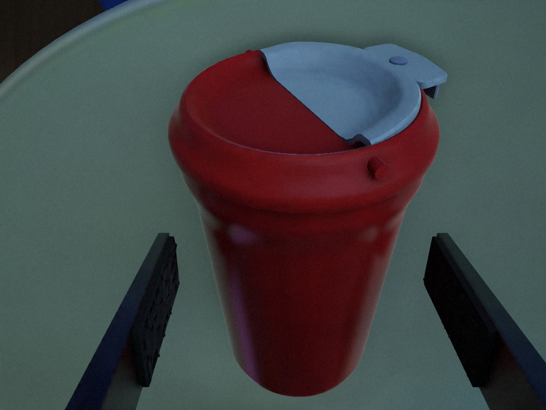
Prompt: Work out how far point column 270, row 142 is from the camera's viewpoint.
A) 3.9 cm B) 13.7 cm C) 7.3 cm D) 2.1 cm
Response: B

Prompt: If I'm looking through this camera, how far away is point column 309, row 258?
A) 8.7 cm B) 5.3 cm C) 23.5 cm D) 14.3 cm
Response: D

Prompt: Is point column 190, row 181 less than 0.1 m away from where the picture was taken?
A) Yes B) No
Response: B

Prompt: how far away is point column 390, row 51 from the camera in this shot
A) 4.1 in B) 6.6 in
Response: B

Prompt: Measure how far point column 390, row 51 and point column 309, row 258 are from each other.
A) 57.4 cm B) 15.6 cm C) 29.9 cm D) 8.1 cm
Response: D

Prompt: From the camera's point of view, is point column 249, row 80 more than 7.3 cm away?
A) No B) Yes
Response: B

